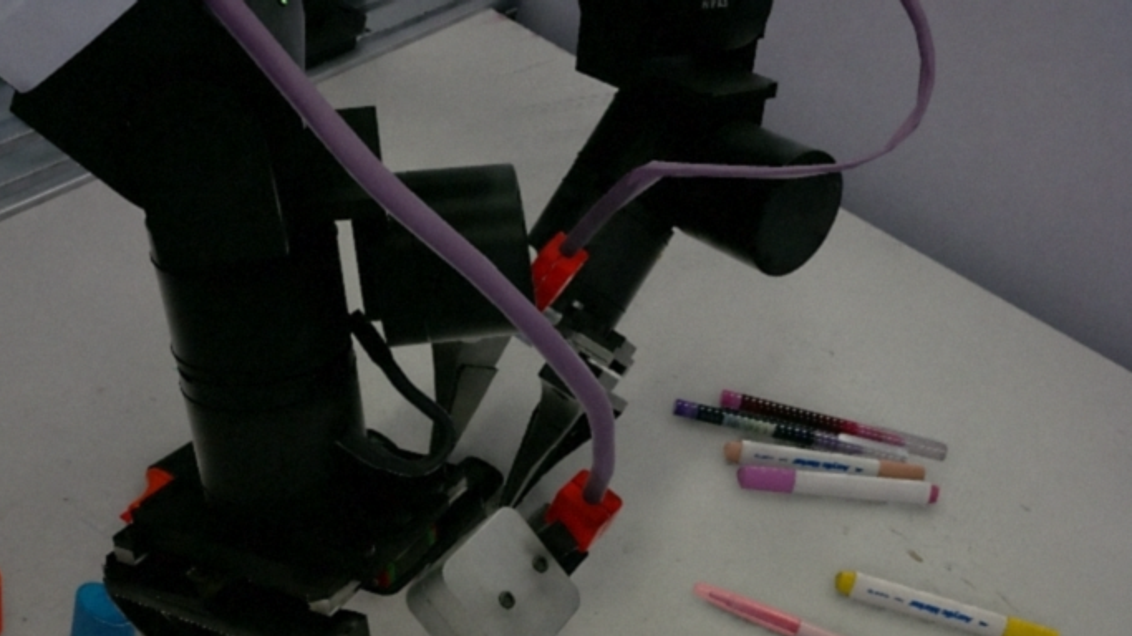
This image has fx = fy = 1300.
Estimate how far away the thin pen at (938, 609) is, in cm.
69.8
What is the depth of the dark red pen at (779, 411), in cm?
79.2
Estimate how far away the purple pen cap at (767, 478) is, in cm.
71.5
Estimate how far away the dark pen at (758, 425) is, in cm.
77.1
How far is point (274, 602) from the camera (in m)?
0.436
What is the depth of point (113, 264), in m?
0.690
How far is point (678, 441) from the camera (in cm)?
72.5
